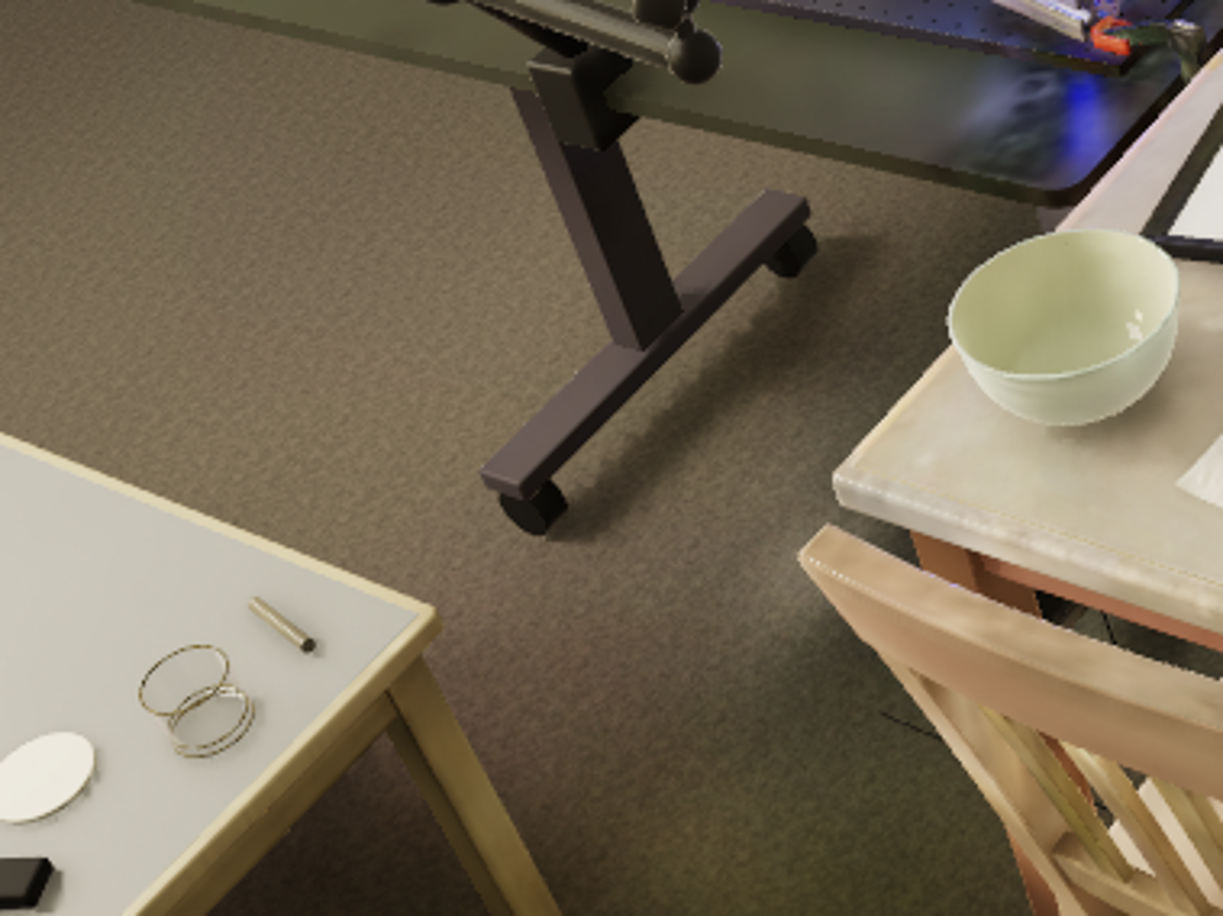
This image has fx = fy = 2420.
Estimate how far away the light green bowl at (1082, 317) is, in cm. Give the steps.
Real size ≈ 15.1 cm
Edges: (948, 327), (1177, 327)
Size in the image = 1177 - 948 = 229 px
Distance = focal length × real size / size in the image = 2420 × 15.1 / 229 = 159.6 cm
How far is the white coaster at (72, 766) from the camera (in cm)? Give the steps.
Real size ≈ 9.7 cm
Edges: (0, 820), (83, 737)
Size in the image = √((83 - 0)² + (820 - 737)²) = 117 px
Distance = focal length × real size / size in the image = 2420 × 9.7 / 117 = 200.6 cm
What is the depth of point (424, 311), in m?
3.21
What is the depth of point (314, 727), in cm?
201.5
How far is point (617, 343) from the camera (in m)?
2.88
